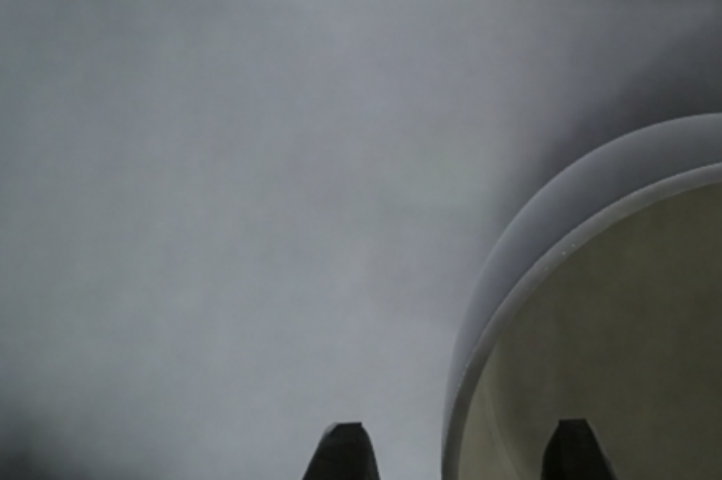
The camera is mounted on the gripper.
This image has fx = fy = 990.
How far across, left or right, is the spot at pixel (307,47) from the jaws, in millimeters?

34 mm left.

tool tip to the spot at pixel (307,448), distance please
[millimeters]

~100 mm.

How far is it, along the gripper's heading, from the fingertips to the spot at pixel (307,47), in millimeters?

~110 mm.

